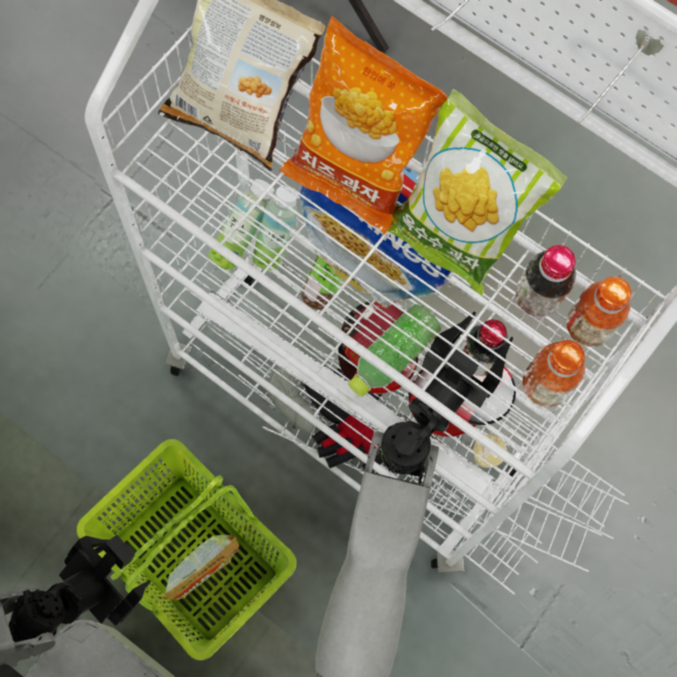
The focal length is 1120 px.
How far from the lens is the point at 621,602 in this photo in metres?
2.226

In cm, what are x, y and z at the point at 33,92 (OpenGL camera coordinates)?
(-68.8, 55.6, -253.2)

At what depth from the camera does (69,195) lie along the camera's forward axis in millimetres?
2459

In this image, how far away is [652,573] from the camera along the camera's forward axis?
7.364 feet

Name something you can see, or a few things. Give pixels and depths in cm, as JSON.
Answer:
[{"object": "green chips bag", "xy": [468, 187], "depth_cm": 133.6}, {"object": "orange snack bag", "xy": [367, 160], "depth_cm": 139.3}, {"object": "lime green basket", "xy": [286, 562], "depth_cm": 208.1}, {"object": "snack rack", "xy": [617, 378], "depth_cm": 119.6}, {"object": "orange bottle", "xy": [597, 308], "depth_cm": 133.4}]

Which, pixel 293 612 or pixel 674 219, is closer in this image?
pixel 293 612

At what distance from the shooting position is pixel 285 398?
194.3 centimetres

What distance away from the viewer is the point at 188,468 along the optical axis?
85.32 inches

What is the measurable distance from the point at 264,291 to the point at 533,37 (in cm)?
136.3

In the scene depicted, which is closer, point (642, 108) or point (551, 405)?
point (642, 108)

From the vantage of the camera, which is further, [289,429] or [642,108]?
[289,429]

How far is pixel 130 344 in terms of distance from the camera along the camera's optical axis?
236.1 centimetres

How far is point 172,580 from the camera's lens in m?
2.046

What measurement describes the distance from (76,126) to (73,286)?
14.96 inches

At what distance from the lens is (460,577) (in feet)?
7.326

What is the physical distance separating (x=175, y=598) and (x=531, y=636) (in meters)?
0.703

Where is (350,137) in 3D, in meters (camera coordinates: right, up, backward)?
(0.015, 0.249, -1.388)

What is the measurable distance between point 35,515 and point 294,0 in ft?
4.281
